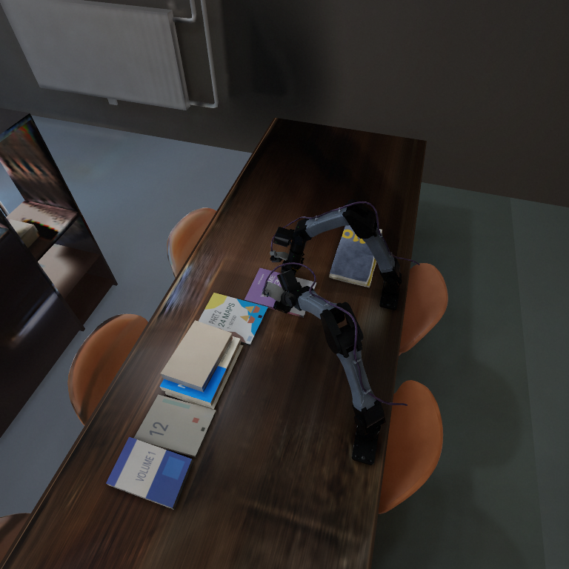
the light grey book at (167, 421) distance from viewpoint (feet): 4
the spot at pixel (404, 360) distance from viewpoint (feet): 8
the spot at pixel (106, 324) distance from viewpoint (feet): 5
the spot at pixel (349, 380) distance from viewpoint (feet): 4
